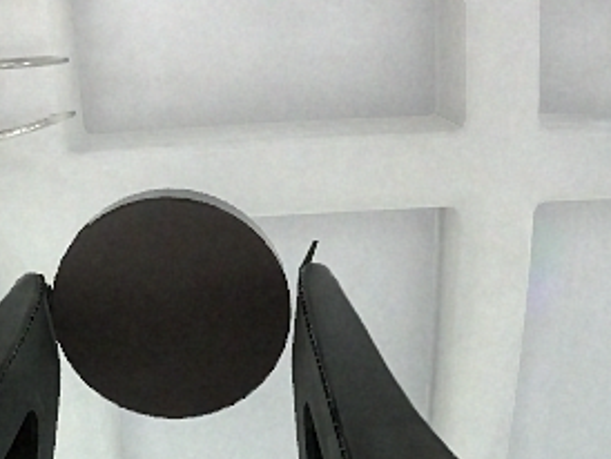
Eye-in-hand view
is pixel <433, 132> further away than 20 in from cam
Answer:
no
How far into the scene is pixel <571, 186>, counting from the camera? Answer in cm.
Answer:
16.6
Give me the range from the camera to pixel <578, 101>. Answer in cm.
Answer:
18.3
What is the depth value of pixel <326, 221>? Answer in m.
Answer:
0.186
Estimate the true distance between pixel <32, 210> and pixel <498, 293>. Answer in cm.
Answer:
10.9
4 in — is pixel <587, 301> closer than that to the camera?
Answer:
no
